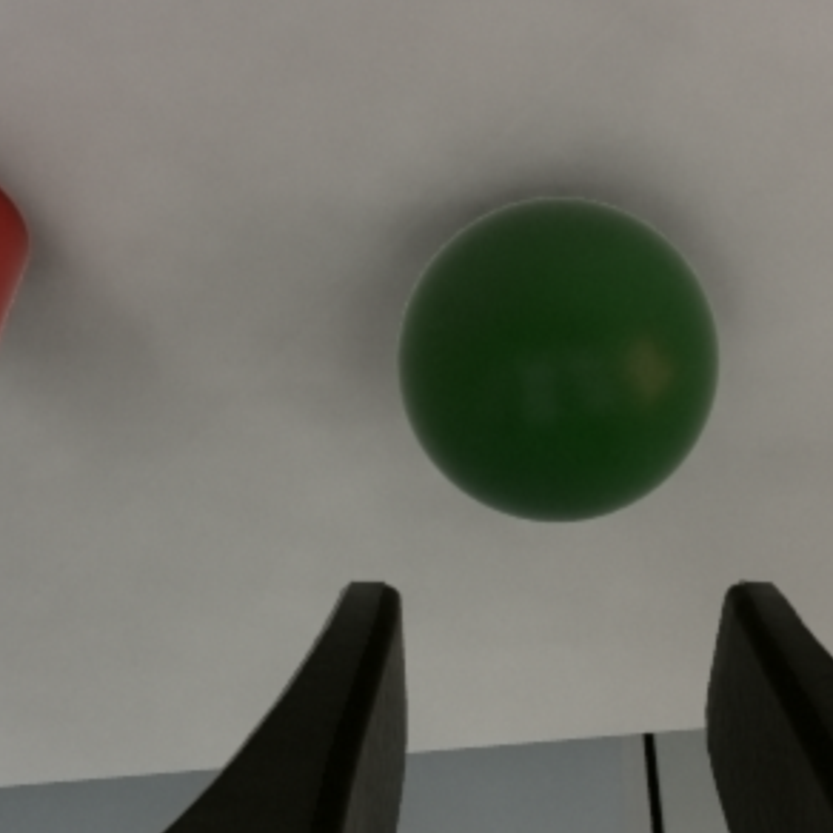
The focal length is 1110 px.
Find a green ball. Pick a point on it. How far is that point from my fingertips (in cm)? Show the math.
Where the fingertips would meet: pixel (556, 656), depth ≈ 13.5 cm
Green ball: pixel (589, 343), depth ≈ 13.3 cm
Forward = object depth - fingertip depth = 13.3 - 13.5 = -0.2 cm
Right of the fingertips ≈ 0.4 cm
Down from the fingertips ≈ -3.8 cm
Distance = √(forward² + right² + down²) = √((-0.2)² + 0.4² + (-3.8)²) = 3.8 cm
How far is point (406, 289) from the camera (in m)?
0.17
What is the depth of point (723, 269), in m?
0.17
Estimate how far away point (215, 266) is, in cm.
17.1
